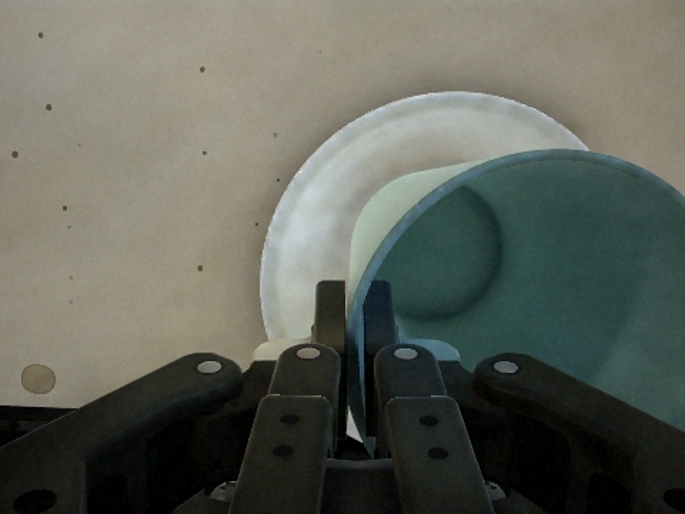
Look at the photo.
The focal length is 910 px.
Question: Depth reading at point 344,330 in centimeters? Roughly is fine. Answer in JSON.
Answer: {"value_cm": 19}

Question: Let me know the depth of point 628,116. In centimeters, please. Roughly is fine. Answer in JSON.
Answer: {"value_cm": 35}

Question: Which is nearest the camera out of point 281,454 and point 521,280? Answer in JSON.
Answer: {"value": "point 281,454"}

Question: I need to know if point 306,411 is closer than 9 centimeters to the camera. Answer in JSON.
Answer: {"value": false}

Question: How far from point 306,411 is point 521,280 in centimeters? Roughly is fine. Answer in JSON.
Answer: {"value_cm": 17}

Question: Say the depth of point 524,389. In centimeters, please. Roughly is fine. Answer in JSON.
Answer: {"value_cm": 16}

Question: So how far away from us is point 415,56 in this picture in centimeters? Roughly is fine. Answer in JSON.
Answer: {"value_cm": 34}

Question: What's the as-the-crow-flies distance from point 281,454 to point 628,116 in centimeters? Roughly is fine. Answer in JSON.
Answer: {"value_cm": 27}

